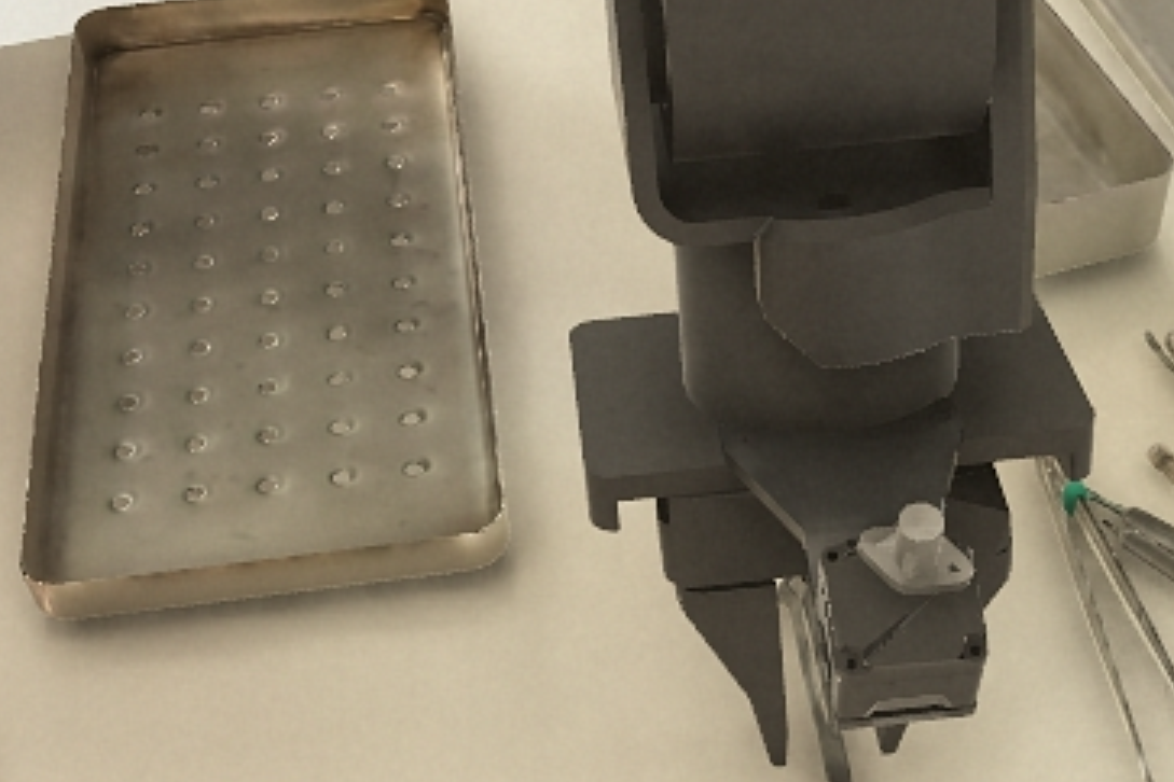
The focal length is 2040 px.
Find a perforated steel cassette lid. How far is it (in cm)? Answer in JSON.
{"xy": [451, 505], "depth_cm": 55.0}
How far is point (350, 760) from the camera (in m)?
0.497
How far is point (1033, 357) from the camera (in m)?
0.424
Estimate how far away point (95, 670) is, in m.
0.518
